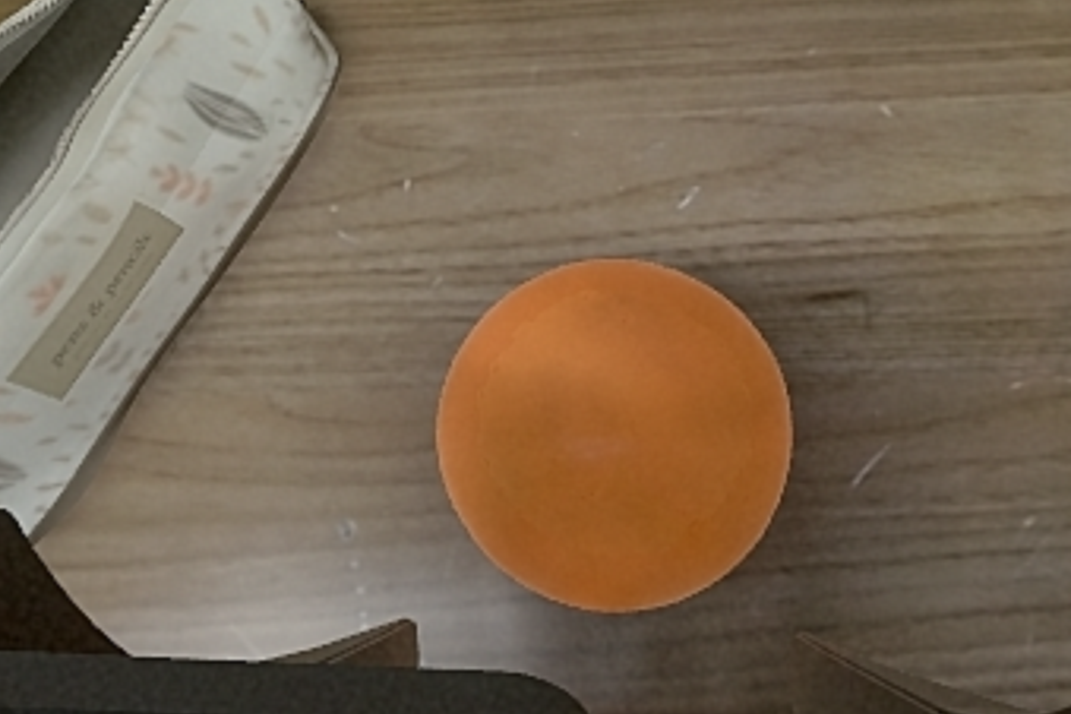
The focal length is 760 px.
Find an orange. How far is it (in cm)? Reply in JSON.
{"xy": [620, 481], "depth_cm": 13.4}
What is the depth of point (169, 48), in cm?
20.1
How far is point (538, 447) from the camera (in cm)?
13.6
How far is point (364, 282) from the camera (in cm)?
21.9
